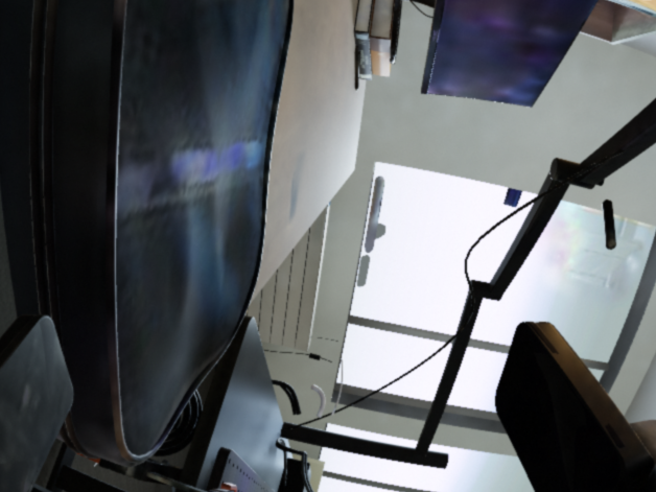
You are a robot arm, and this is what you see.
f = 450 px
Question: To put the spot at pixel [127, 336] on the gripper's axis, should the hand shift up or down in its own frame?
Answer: down

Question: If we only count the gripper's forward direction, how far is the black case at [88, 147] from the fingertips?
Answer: about 3.5cm

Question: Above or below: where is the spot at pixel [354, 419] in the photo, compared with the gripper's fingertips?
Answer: below

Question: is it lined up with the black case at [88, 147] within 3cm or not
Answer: no

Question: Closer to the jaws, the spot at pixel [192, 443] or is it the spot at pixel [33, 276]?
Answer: the spot at pixel [33, 276]

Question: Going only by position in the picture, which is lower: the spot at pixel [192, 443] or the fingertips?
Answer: the spot at pixel [192, 443]

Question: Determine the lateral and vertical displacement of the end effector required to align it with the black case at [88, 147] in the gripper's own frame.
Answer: left: 5.1cm and up: 3.3cm

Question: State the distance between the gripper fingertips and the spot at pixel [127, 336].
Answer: about 7.6cm

